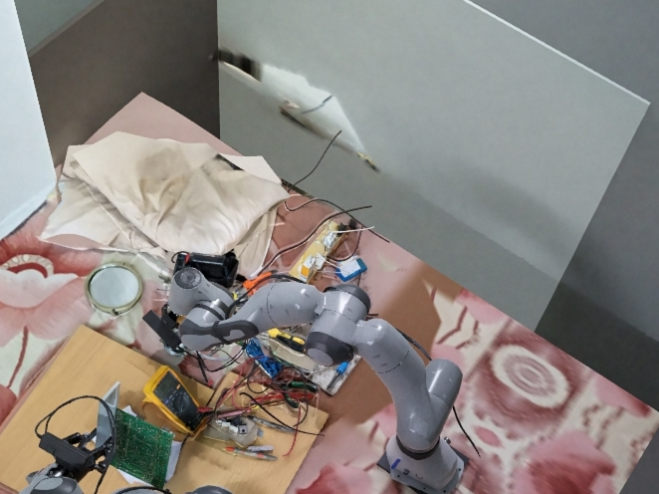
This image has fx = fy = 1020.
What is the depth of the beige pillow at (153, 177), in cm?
328.0
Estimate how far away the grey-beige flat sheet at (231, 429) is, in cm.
294.9
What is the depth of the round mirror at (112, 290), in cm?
317.8
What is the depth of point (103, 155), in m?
3.151
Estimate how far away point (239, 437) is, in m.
2.834
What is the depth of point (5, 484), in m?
2.692
